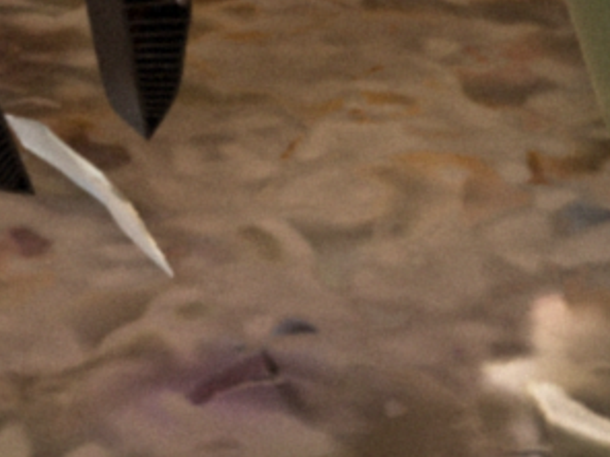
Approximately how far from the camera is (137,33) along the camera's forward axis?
465 millimetres

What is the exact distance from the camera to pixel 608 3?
476 mm

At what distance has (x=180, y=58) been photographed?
1.568ft

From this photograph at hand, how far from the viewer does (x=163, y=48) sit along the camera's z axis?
478 millimetres

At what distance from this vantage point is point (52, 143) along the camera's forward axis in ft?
1.680

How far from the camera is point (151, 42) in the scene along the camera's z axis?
471 mm

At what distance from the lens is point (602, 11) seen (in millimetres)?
484

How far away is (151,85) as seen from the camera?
18.76 inches
